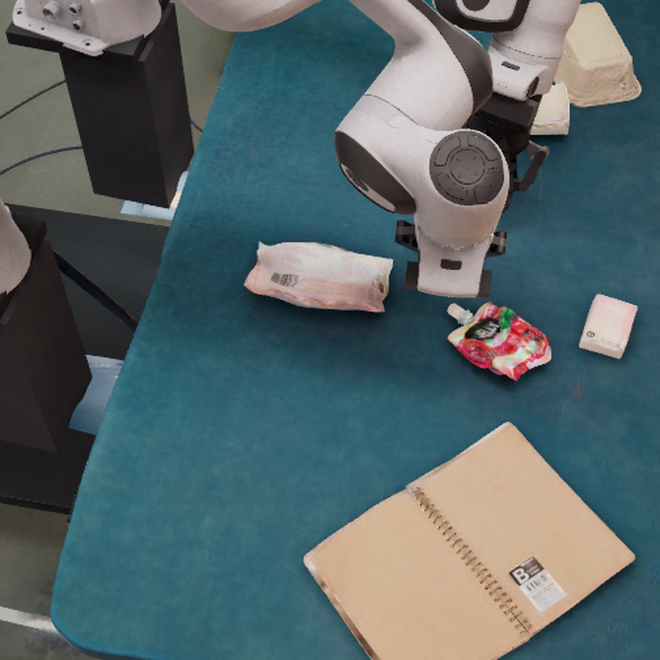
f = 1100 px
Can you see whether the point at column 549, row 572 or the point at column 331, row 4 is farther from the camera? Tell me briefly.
Probably the point at column 331, row 4.
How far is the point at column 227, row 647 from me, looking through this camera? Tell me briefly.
It's roughly 1.14 metres from the lens.
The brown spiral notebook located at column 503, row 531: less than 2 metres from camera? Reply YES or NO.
YES
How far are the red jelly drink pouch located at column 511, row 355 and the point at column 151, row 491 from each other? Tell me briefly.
Approximately 0.45 metres.
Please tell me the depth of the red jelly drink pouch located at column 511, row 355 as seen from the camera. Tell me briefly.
The red jelly drink pouch located at column 511, row 355 sits about 1.31 metres away.
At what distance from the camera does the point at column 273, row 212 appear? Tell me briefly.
1.48 metres or so.
